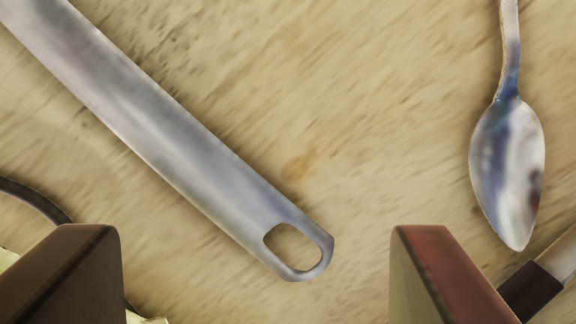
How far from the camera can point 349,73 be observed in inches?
6.74

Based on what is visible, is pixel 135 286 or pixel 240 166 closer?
pixel 240 166

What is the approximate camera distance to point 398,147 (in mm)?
178

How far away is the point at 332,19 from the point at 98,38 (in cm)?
7.1

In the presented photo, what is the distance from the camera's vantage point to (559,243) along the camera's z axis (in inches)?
7.02

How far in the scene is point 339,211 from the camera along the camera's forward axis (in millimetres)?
183

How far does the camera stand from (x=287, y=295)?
19.1 cm

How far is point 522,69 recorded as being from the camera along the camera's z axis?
172 mm

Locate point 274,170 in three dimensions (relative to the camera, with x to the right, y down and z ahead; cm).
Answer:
(-0.4, 0.3, 17.9)

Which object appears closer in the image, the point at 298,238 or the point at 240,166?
the point at 240,166

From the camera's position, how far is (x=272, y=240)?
0.185 meters

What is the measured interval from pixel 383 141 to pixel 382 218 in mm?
28

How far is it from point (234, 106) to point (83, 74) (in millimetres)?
48

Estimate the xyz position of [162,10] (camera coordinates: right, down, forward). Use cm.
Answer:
(-4.0, -4.8, 16.5)

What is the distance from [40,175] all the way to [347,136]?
10.5 cm

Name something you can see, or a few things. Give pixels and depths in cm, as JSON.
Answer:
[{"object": "slotted spatula", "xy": [133, 114], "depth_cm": 15.0}, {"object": "metal spoon", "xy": [505, 202], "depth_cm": 17.9}]

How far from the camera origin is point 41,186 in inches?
7.00

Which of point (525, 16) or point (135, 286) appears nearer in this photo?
point (525, 16)
